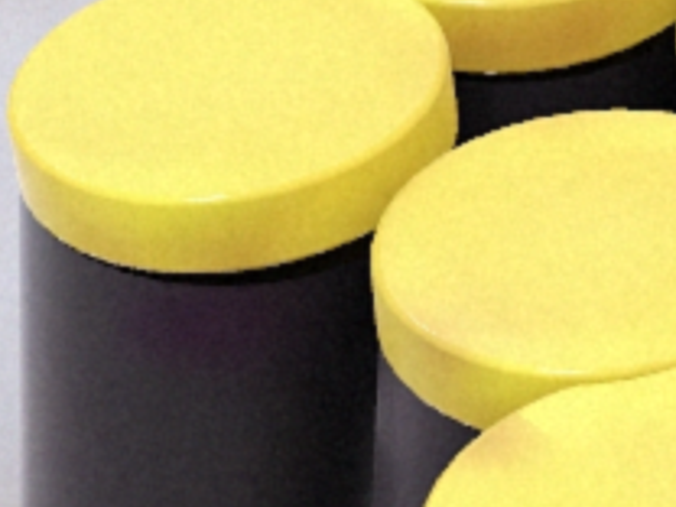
(1) What is the direct line distance between pixel 287,79 and pixel 550,131?
A) 20 mm B) 32 mm
Solution: A) 20 mm
(2) How far off is pixel 550,131 from whoever took this picture?
A) 1005 mm B) 460 mm
Solution: B) 460 mm
(3) What's the depth to pixel 641,307?
A) 441 mm B) 966 mm
Solution: A) 441 mm
(4) Please report the distance between the lens and pixel 219,216.
A) 453 mm B) 205 mm C) 305 mm
Solution: A) 453 mm
(5) Work out how far pixel 131,229 is from the camera's viewpoint.
A) 455 mm B) 804 mm
Solution: A) 455 mm
(6) Is pixel 151,323 in excess of 200 mm from the lens?
A) No B) Yes
Solution: B) Yes
